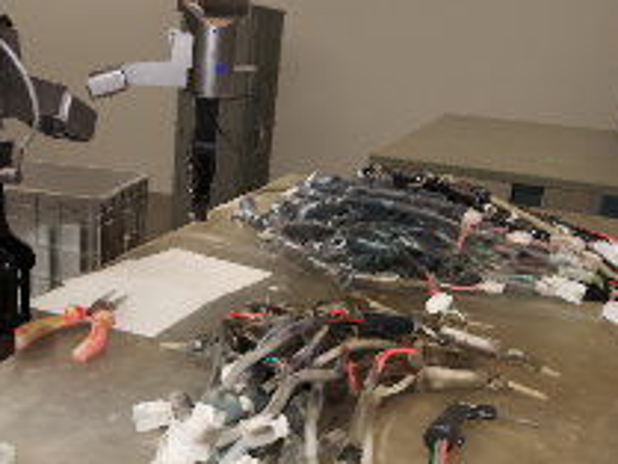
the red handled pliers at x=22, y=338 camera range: 23.5 in.
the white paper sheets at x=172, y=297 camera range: 30.4 in.
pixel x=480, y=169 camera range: 80.6 in.
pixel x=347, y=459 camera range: 18.2 in.
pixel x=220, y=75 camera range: 35.2 in.
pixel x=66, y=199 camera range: 69.0 in.
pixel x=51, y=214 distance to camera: 70.0 in.
